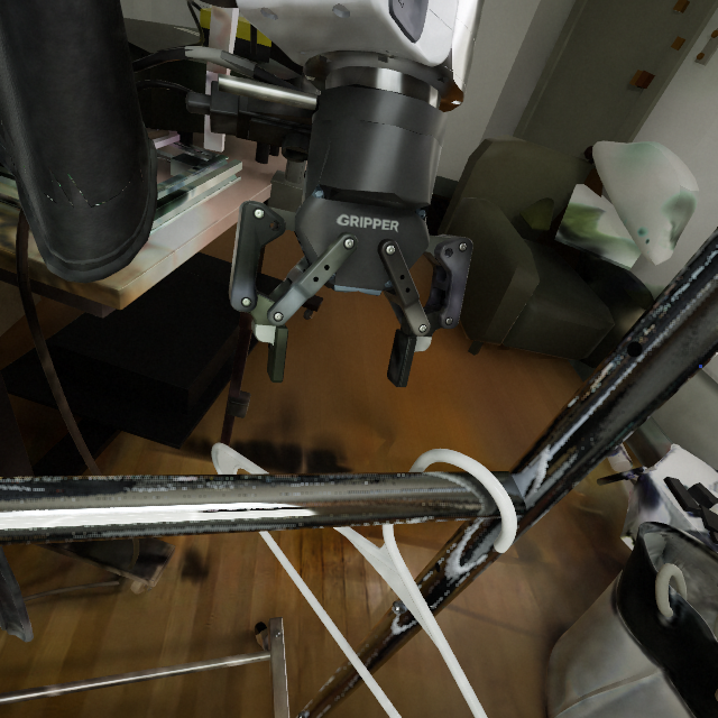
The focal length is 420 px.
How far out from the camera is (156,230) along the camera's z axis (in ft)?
1.651

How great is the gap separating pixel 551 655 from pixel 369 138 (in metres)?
1.224

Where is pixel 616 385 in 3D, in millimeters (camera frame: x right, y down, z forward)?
(93, 10, 154)

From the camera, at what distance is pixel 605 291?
6.237 ft

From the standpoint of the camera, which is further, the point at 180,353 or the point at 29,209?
the point at 180,353

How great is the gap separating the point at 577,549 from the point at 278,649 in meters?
0.944

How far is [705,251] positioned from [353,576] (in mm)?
1059

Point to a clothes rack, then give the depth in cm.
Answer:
(60, 511), 13.7 cm

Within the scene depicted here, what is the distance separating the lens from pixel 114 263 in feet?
0.694

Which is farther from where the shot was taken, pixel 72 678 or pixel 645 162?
pixel 645 162

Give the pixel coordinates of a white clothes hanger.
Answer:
(393,562)

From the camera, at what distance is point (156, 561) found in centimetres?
84.2

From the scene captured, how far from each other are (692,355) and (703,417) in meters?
1.748

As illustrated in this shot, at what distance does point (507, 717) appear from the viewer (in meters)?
0.891

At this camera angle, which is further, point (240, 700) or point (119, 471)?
point (119, 471)

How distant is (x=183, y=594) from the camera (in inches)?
35.24

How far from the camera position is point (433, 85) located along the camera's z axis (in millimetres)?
212

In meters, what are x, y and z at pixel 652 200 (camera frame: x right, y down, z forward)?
(1.060, -0.574, 1.535)

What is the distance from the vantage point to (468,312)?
1.854 metres
